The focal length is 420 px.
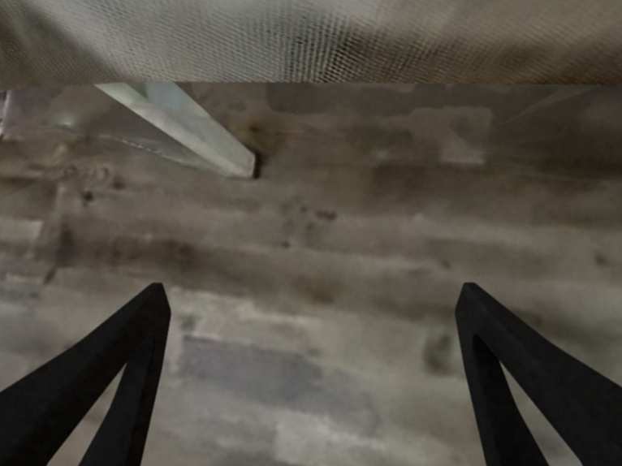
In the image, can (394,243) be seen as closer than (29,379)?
No

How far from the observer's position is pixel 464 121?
82.0 cm

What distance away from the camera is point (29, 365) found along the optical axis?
0.959 metres

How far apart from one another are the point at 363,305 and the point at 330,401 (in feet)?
0.628

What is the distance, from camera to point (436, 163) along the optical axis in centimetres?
82.0

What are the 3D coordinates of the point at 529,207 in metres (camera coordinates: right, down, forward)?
(0.400, -0.047, 0.772)

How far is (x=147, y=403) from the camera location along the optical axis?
4.53 inches

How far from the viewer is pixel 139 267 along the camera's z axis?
0.932 metres

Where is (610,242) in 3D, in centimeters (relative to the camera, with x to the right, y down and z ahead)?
(52.2, 1.6, 73.5)

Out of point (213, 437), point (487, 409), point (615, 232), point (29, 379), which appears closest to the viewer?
point (29, 379)

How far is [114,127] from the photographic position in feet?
3.277

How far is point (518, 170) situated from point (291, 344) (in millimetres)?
546

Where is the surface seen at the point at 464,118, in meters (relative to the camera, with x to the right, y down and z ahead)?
(0.300, -0.224, 0.820)

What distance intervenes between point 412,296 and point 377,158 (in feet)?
0.921

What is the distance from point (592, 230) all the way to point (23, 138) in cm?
127.8

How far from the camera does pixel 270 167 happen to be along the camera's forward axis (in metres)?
0.896

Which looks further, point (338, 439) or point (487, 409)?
point (338, 439)

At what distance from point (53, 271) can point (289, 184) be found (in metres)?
0.595

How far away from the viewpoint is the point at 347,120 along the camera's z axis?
0.872m

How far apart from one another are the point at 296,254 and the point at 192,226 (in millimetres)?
245

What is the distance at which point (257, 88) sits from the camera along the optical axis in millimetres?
929

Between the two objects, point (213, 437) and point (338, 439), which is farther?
point (213, 437)

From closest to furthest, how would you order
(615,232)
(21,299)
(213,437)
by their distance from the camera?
(615,232), (213,437), (21,299)
